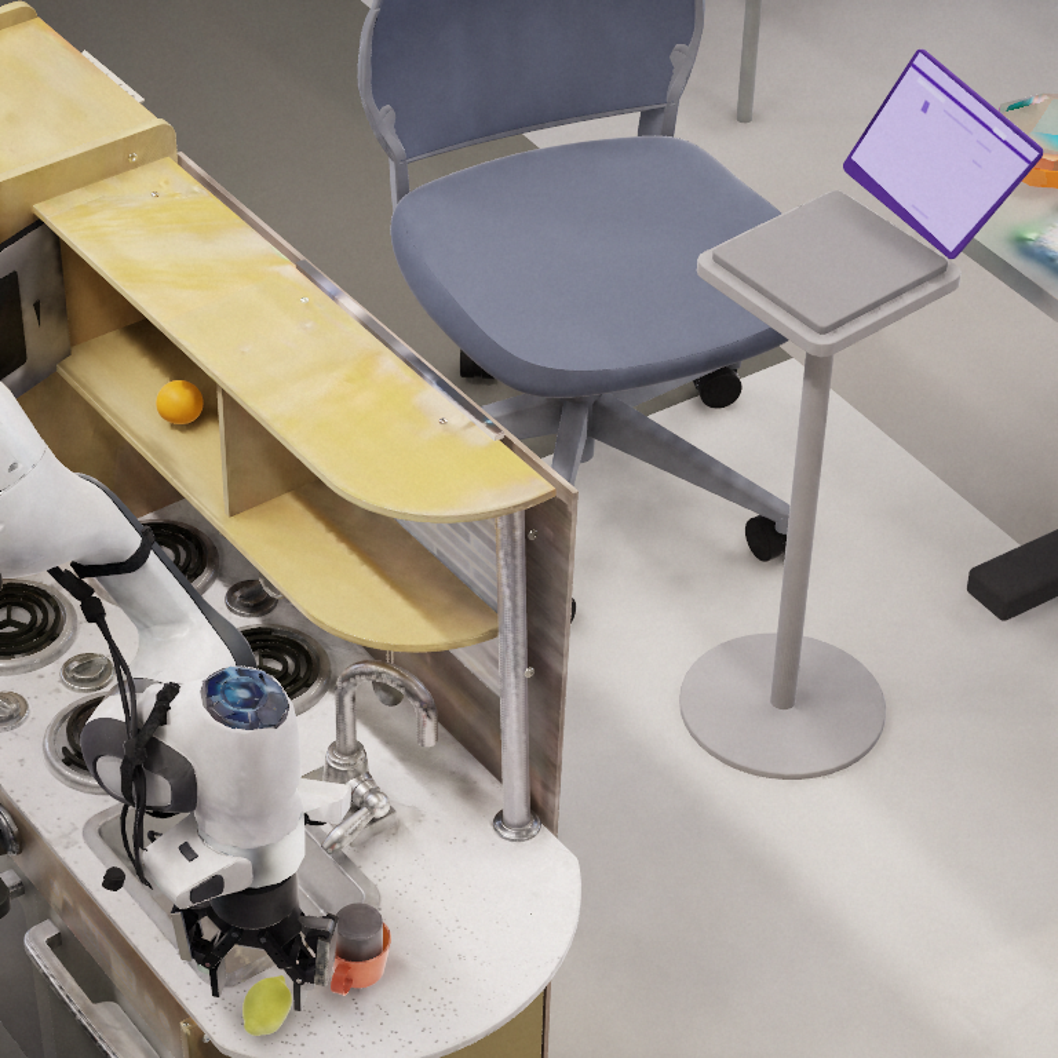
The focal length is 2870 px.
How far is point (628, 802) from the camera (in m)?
3.485
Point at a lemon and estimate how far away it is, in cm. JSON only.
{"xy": [270, 998], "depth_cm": 246.2}
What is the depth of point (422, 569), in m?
2.574
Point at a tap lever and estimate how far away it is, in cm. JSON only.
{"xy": [368, 794], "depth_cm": 263.1}
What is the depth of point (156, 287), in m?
2.599
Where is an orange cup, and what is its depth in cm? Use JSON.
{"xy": [340, 980], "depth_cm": 248.2}
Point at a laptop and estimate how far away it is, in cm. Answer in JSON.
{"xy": [971, 164], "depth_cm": 312.1}
